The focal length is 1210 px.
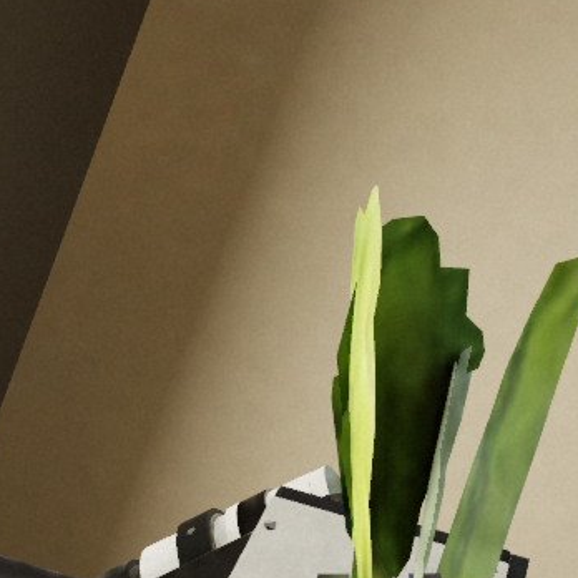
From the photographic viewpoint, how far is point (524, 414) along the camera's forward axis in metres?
0.17

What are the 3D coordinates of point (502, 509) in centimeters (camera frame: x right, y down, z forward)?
(3.0, 3.1, 16.6)

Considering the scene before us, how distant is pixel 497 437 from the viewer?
160 mm

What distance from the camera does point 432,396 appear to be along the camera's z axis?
170mm

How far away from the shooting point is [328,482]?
64.5 centimetres

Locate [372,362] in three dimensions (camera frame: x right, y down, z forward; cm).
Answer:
(0.9, 0.8, 13.4)

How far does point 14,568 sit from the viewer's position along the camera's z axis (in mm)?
346

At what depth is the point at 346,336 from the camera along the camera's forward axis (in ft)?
0.50

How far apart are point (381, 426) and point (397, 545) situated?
0.066ft

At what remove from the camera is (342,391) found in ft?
0.51

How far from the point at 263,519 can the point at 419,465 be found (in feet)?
0.68

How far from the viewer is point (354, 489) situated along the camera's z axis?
150 mm

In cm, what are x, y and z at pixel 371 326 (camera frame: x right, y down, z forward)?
(0.9, 0.4, 13.8)

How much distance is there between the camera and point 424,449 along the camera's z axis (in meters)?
0.17
